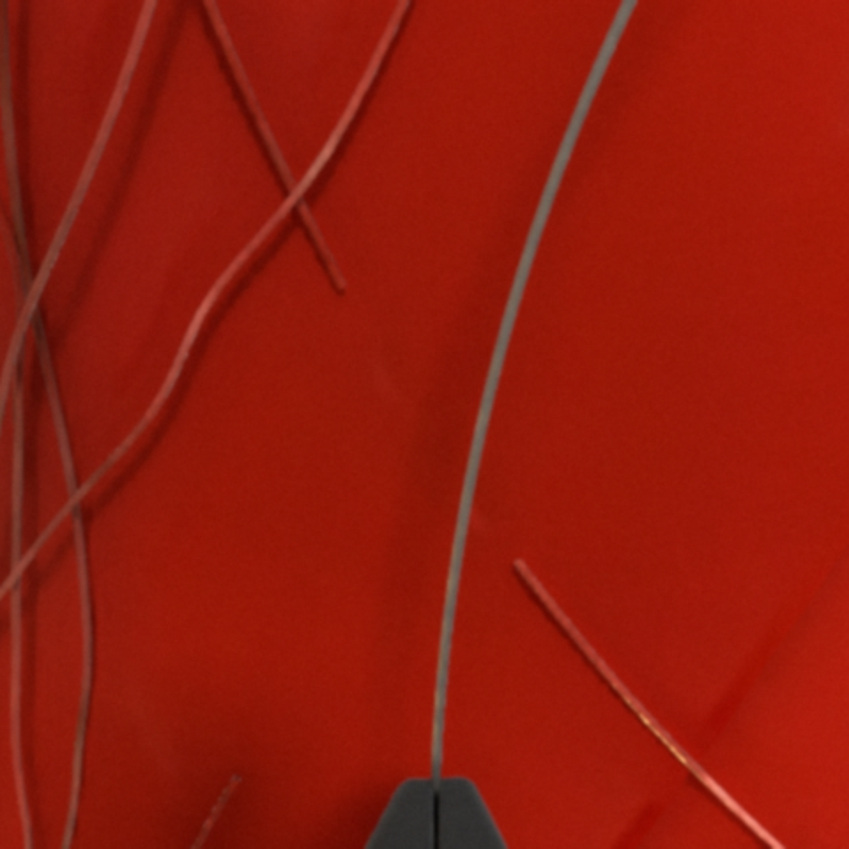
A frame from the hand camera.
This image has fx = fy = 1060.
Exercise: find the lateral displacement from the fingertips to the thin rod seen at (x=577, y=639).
right 17 millimetres
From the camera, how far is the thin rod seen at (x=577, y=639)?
130 millimetres
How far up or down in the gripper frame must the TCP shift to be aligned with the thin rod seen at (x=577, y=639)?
up 6 millimetres
